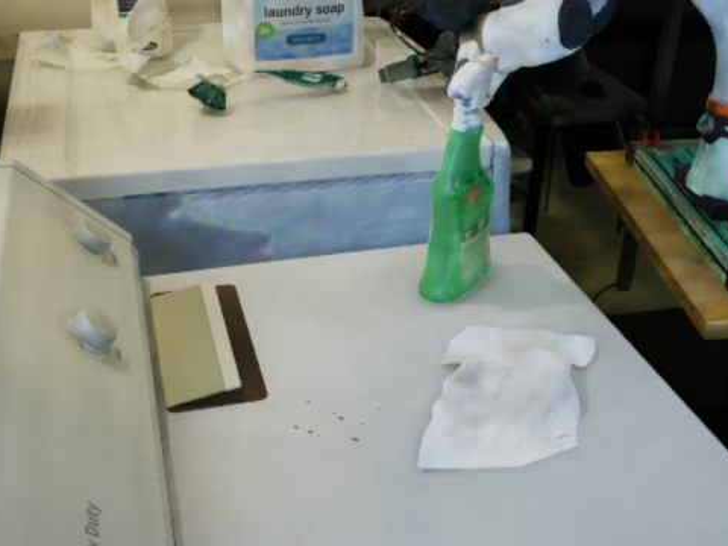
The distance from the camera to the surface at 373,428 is 0.87 m.
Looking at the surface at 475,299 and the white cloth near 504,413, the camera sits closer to the white cloth near 504,413.
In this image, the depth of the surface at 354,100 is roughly 1.40 m.
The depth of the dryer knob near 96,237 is 0.95 m.
